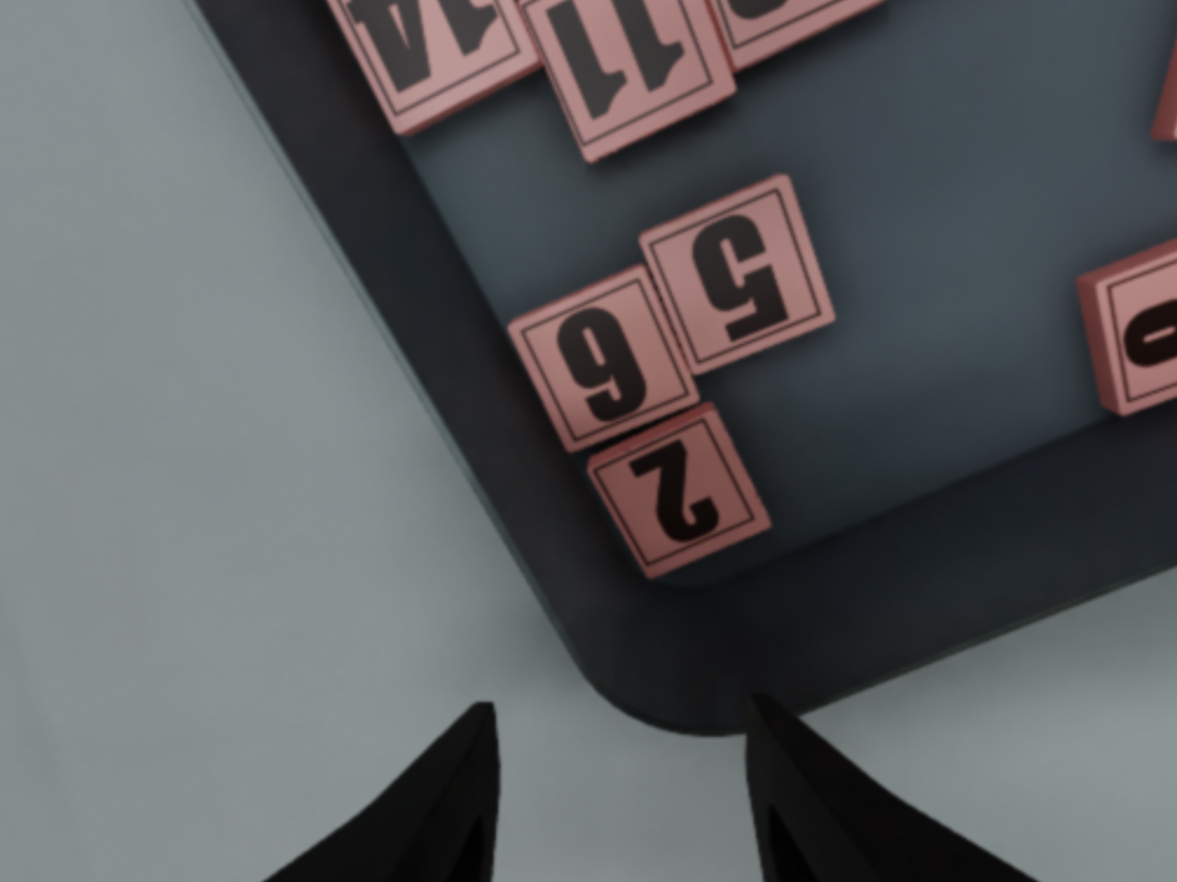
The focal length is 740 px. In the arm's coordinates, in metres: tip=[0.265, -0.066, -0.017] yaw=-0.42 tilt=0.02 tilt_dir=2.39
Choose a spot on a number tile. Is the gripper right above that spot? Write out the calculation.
Number tile: at (604, 12)
Spot straight below the gripper: (618, 536)
Offset right in the picture ≈ 0.000 m
Offset up in the picture ≈ 0.106 m
Picture right, in the arm's axes = (cos(yaw), sin(yaw)) = (cos(-0.42), sin(-0.42)) = (0.913, -0.408)
Picture up, in the arm's axes = (-sin(yaw), cos(yaw)) = (0.408, 0.913)
Move = offset right · picture right + offset up · picture up = 0.000 · (0.913, -0.408) + 0.106 · (0.408, 0.913) = (0.043, 0.097) m
Target = tip + move = (0.265, -0.066) + (0.043, 0.097) = (0.308, 0.031) m
Length of the move = √(0.043² + 0.097²) = 0.106 m
Lined up (within 0.02 m)? 0.106 ≥ 0.02, so no
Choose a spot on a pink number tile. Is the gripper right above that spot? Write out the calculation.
Pink number tile: at (651, 499)
Spot straight below the gripper: (618, 536)
Offset right in the picture ≈ 0.008 m
Offset up in the picture ≈ 0.012 m
Picture right, in the arm's axes = (cos(yaw), sin(yaw)) = (cos(-0.42), sin(-0.42)) = (0.913, -0.408)
Picture up, in the arm's axes = (-sin(yaw), cos(yaw)) = (0.408, 0.913)
Move = offset right · picture right + offset up · picture up = 0.008 · (0.913, -0.408) + 0.012 · (0.408, 0.913) = (0.012, 0.008) m
Target = tip + move = (0.265, -0.066) + (0.012, 0.008) = (0.277, -0.058) m
Length of the move = √(0.012² + 0.008²) = 0.014 m
Lined up (within 0.02 m)? 0.014 < 0.02, so yes
